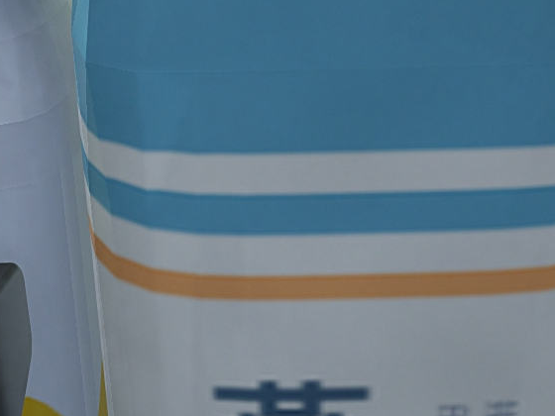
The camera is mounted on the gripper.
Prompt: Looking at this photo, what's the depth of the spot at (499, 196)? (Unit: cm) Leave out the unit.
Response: 8.9

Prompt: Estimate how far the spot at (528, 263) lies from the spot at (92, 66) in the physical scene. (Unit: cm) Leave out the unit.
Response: 3.9

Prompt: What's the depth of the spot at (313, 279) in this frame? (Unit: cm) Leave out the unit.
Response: 9.1

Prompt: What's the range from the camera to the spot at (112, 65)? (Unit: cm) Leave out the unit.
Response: 8.5

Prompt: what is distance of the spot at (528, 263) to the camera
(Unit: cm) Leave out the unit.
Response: 9.1

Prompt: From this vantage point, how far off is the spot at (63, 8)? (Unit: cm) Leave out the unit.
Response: 14.1

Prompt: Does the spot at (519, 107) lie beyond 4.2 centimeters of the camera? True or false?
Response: True

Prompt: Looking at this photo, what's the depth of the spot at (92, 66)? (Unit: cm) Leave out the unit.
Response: 8.6

